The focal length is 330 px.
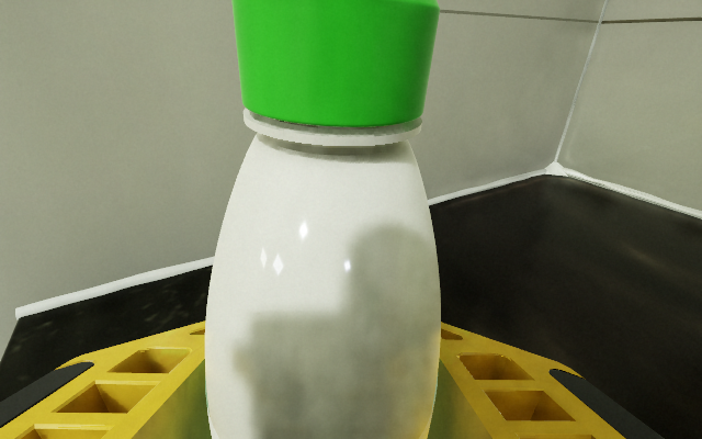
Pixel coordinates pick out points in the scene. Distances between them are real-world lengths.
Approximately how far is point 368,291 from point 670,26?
42.5 centimetres

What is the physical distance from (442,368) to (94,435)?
0.059m

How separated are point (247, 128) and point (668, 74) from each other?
1.252 feet

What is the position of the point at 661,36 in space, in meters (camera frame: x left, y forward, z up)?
(-0.287, 0.302, 0.169)

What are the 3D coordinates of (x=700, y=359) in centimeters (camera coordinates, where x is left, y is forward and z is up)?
(-17.9, 16.7, -7.2)

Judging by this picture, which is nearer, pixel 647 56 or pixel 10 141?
pixel 10 141

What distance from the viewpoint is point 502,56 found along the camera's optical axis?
293 millimetres

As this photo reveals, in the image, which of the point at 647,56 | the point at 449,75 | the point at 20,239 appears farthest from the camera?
the point at 647,56

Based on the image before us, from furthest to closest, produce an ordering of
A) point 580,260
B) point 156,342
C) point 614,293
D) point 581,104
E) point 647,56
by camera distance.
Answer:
point 581,104 → point 647,56 → point 580,260 → point 614,293 → point 156,342

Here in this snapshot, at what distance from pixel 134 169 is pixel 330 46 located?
195mm

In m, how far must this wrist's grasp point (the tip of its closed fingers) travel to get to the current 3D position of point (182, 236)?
0.165

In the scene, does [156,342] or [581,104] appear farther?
[581,104]

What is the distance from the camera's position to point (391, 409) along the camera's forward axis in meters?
0.043

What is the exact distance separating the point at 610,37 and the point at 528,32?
0.374 feet

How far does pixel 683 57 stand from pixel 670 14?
1.59 inches

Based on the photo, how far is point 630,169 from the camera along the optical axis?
0.346 m

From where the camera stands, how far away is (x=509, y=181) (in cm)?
37.4

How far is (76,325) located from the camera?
0.599 feet

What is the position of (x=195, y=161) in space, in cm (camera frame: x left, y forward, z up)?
(9.6, 20.3, 3.6)

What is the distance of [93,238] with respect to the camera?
193mm

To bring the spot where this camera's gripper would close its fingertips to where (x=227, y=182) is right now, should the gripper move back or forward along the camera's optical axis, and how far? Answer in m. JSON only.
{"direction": "forward", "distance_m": 0.124}

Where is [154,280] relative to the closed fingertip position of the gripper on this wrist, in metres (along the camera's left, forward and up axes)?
(0.124, 0.123, -0.009)

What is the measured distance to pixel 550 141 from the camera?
1.271 feet

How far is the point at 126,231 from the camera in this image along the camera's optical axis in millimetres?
200

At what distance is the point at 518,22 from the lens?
28.5cm

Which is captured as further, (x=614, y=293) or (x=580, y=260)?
(x=580, y=260)

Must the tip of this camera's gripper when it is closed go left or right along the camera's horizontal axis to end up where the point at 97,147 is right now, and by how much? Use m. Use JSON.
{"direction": "left", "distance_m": 0.130}
